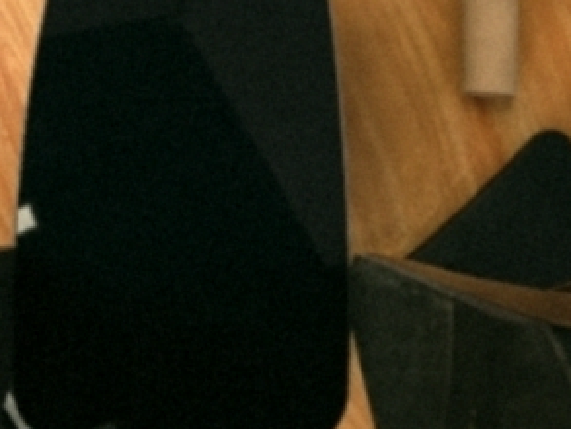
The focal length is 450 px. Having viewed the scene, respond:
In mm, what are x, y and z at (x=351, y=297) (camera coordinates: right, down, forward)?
(15, 18, 97)

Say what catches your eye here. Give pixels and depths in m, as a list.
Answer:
- black phone stand (542,246): 0.181 m
- small wooden cylinder (499,80): 0.152 m

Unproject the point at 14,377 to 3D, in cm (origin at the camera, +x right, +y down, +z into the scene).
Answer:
(-5.4, 3.5, 7.7)

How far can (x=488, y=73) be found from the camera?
153 mm

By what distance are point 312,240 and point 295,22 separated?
0.164 ft

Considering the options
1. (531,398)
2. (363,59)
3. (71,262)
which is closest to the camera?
(531,398)

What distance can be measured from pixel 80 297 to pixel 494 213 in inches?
6.35

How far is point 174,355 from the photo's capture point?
0.084 metres

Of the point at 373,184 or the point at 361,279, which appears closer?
the point at 361,279

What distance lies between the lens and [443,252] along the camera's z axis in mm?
182

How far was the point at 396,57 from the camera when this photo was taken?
17.4cm

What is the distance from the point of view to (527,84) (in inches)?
6.88

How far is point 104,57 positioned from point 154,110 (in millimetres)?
17

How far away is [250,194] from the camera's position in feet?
0.299

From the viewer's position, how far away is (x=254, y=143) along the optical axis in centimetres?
9.3

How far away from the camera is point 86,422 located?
0.079 meters

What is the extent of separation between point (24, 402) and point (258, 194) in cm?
6.6

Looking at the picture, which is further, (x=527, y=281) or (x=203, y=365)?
(x=527, y=281)
